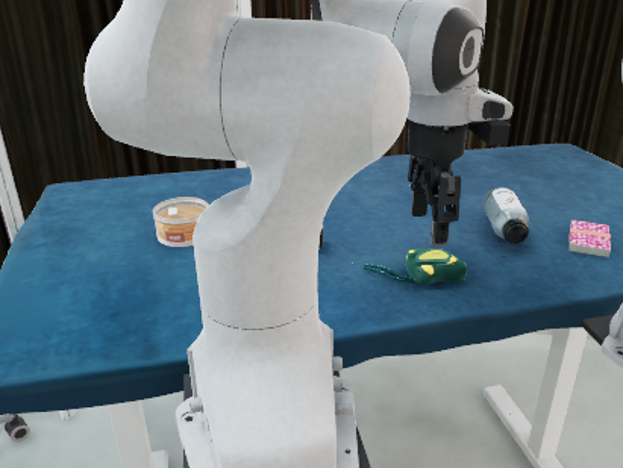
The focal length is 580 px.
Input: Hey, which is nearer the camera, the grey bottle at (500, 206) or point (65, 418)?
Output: the grey bottle at (500, 206)
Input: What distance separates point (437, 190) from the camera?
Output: 753 mm
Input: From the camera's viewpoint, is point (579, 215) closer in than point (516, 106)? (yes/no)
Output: yes
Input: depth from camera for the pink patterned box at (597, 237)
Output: 915 mm
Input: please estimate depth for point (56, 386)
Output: 674 mm
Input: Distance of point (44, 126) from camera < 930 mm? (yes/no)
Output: no
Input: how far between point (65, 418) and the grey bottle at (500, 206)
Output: 1306 mm
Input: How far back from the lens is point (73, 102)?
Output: 1270 mm
